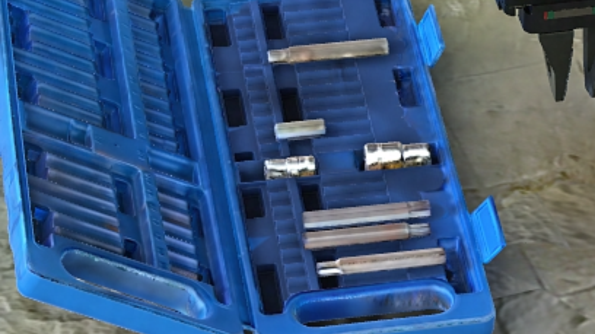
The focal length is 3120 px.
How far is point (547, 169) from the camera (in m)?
1.89
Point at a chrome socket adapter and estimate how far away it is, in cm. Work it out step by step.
Position in the image: (398, 150)
Edges: (364, 157), (431, 153)
Apparent span = √((431 - 364)² + (157 - 153)²) = 67 px
Real span ≈ 4.0 cm
Distance from the camera = focal length × real span / apparent span = 3120 × 4.0 / 67 = 186.3 cm
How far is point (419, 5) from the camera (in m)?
2.02
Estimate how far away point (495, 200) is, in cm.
187.3
